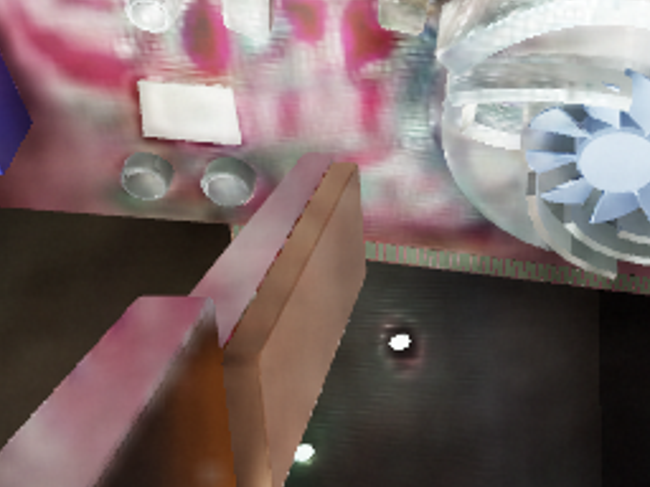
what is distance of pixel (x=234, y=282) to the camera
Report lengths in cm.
About 11.0 cm from the camera.

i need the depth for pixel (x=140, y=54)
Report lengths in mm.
154 mm from the camera.

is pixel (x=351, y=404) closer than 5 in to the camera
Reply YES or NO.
NO

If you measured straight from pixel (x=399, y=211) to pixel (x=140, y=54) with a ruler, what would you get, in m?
Straight line: 0.041 m.

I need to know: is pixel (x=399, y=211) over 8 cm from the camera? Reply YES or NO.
YES

